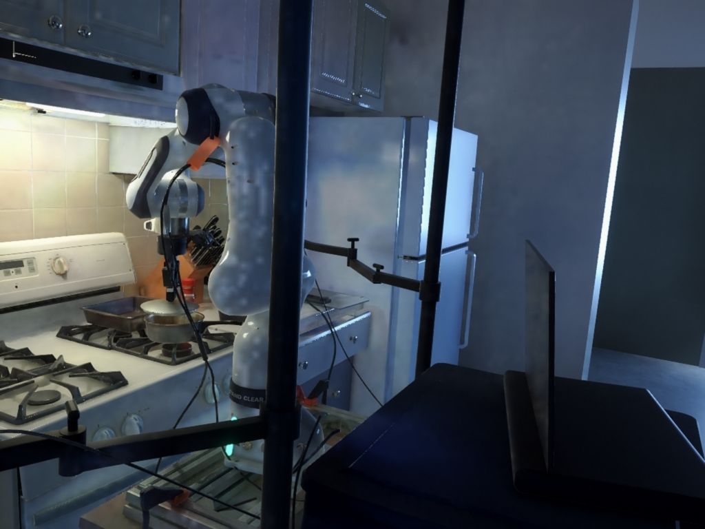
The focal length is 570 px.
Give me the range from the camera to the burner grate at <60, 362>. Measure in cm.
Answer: 135.9
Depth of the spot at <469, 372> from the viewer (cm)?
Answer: 116.7
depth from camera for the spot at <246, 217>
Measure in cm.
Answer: 100.3
